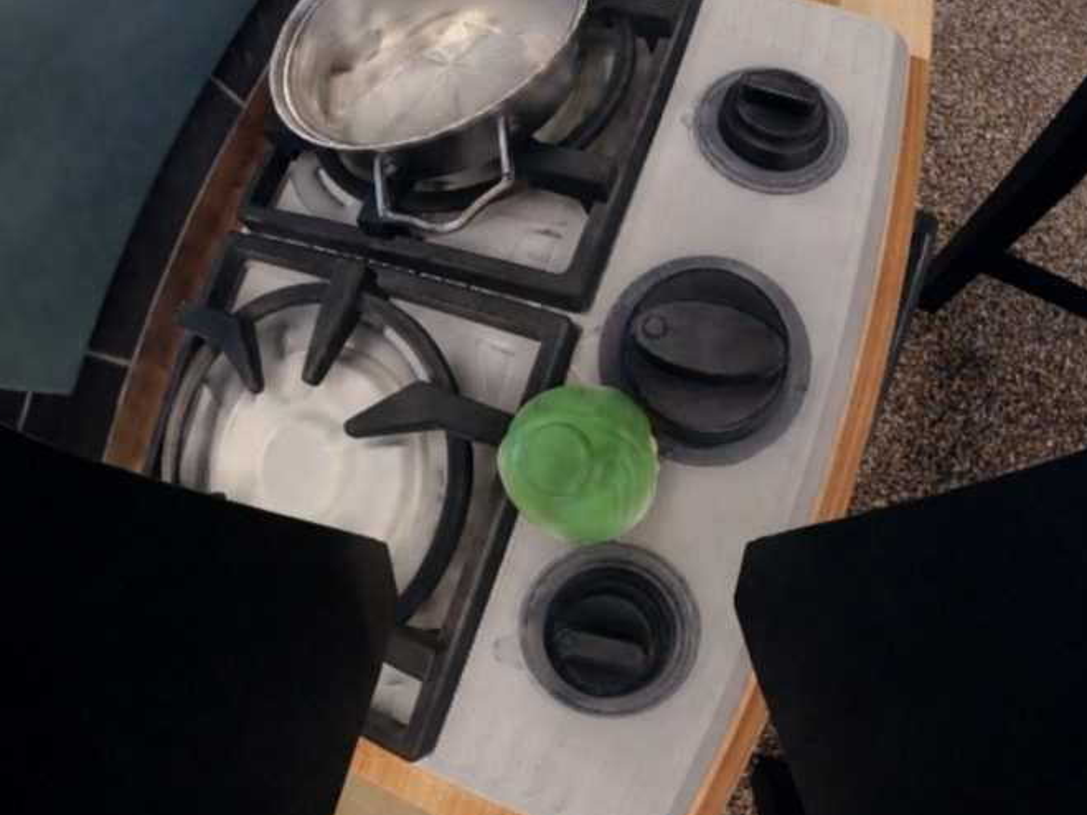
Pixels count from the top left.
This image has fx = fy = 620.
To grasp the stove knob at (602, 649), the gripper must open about 3.5 cm.
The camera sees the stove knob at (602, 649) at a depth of 13.9 cm.
